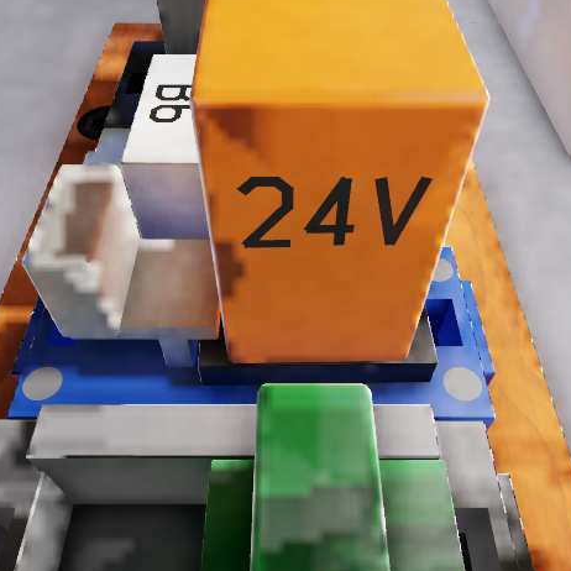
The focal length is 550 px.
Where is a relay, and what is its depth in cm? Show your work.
Location: (286, 76)
Edges: (203, 187), (462, 187)
Size in pixels = 462 - 203 = 259 px
Real size: about 2.6 cm
Depth = focal length * real size / size in pixels = 550 * 2.6 / 259 = 5.5 cm
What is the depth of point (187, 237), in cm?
10.6
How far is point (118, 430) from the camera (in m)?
0.076
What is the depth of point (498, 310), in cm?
12.8
